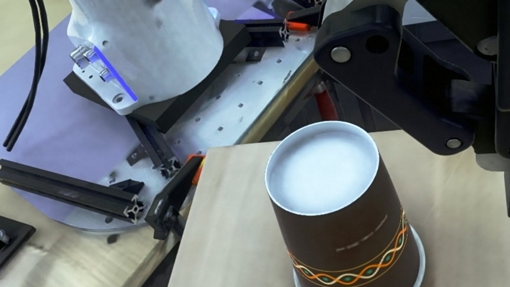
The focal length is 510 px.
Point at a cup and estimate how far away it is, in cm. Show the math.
Location: (322, 177)
Edges: (287, 250), (399, 198)
Size in the image = √((399 − 287)² + (250 − 198)²) = 123 px
True size ≈ 6.8 cm
Distance from the camera = focal length × true size ÷ size in the image = 510 × 6.8 ÷ 123 = 28.2 cm
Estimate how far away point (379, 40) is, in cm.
13.2
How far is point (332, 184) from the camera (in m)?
0.26
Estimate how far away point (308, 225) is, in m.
0.25
